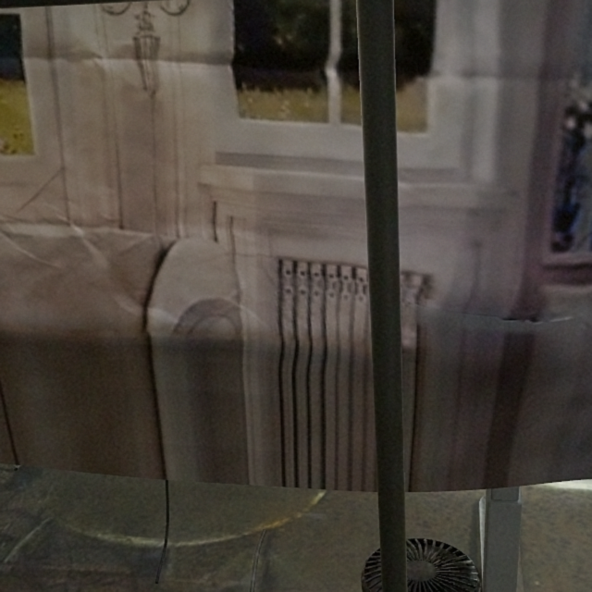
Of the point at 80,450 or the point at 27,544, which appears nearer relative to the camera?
the point at 80,450

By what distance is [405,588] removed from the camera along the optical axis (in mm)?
801

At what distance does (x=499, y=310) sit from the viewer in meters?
0.726

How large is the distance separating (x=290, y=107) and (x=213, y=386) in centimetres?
28.3

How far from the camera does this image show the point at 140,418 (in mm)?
869

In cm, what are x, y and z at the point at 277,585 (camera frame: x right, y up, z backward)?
(-3.4, -54.4, -161.6)

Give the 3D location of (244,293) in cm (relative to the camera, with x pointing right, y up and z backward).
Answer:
(-4.7, 0.2, -79.1)

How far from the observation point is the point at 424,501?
5.830ft

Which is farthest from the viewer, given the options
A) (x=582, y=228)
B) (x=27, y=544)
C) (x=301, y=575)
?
(x=27, y=544)

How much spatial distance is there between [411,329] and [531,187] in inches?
6.52

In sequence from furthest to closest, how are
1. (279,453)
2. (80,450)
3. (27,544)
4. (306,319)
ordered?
(27,544), (80,450), (279,453), (306,319)

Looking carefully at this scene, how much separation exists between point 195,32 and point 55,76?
0.137 m

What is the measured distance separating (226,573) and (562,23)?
1309 mm

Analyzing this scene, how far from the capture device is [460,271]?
28.26 inches

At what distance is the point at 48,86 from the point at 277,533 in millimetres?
1189

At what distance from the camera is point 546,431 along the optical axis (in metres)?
0.795

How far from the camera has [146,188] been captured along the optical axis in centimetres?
78.0

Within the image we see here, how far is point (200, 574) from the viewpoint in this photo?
5.424ft

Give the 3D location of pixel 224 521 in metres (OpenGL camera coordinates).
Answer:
(-0.148, -0.465, -1.774)

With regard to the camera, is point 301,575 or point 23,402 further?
point 301,575

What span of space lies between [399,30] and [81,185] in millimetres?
323

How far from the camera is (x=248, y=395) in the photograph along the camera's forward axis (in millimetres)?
831

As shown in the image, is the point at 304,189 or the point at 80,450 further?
the point at 80,450
